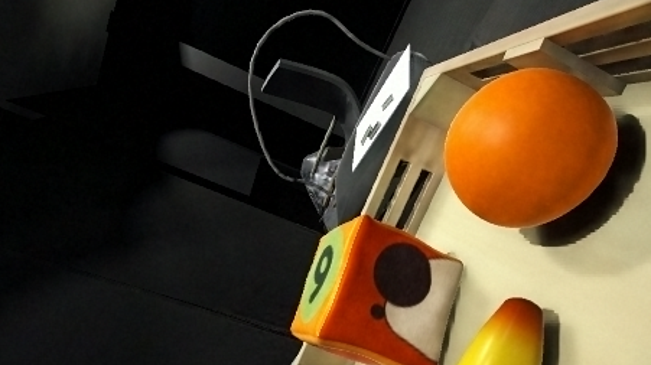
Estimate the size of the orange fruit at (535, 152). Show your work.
Physical size ≈ 6.2 cm
Edges: (476, 93), (583, 200)
Size in pixels = √((583 − 476)² + (200 − 93)²) = 151 px
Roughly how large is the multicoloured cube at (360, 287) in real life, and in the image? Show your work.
Physical size ≈ 9.5 cm
Edges: (309, 271), (448, 316)
Size in pixels = √((448 − 309)² + (316 − 271)²) = 146 px
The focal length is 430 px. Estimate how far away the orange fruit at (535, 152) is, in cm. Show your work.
Depth = focal length × physical size ÷ size in pixels = 430 × 6.2 ÷ 151 = 17.7 cm
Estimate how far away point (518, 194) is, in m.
0.174
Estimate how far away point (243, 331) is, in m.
1.887
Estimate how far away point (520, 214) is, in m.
0.181
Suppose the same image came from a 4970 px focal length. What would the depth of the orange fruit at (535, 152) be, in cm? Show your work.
Depth = focal length × physical size ÷ size in pixels = 4970 × 6.2 ÷ 151 = 204.1 cm
